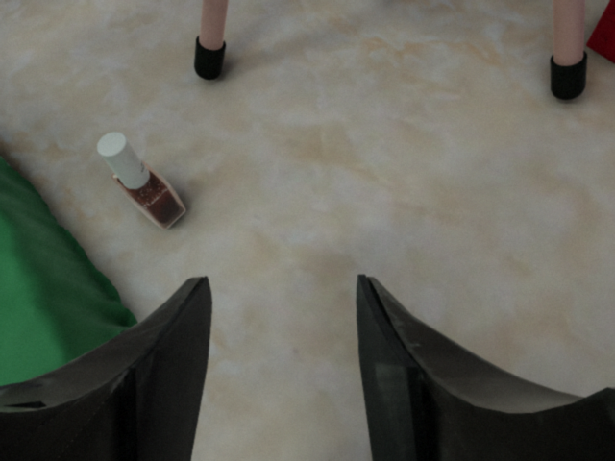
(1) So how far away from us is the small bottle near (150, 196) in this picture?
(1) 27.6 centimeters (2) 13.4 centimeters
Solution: (1) 27.6 centimeters
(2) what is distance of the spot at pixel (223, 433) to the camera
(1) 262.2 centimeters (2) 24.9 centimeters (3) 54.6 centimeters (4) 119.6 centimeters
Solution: (2) 24.9 centimeters
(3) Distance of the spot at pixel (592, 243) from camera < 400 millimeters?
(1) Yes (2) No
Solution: (1) Yes
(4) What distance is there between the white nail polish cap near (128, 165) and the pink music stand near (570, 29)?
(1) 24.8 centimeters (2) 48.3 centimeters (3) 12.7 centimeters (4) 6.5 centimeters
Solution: (1) 24.8 centimeters
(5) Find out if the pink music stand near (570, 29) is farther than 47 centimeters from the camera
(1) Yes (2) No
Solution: (2) No
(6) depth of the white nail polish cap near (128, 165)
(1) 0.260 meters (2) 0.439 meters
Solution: (1) 0.260 meters
